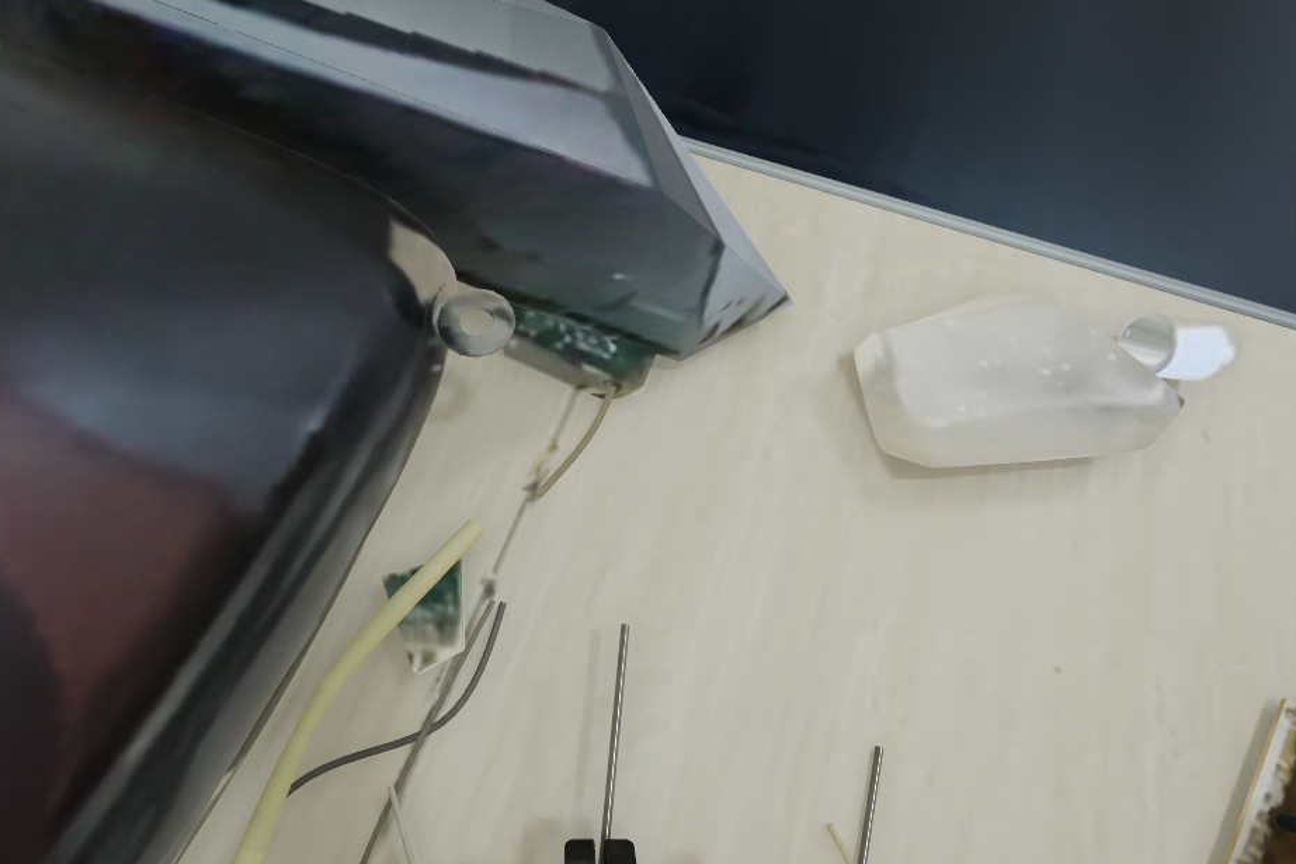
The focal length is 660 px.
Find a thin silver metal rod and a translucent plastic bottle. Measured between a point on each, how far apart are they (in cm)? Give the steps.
Thin silver metal rod: at (607, 830), depth ≈ 17.8 cm
Translucent plastic bottle: at (966, 371), depth ≈ 23.7 cm
Offset across the image ≈ 18.7 cm
Depth offset = 23.7 − 17.8 = 5.9 cm
Distance = √(offset across the image² + depth offset²) = √(18.7² + 5.9²) = 19.6 cm
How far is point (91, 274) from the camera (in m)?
0.146
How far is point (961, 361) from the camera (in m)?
0.239
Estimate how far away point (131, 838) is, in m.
0.144
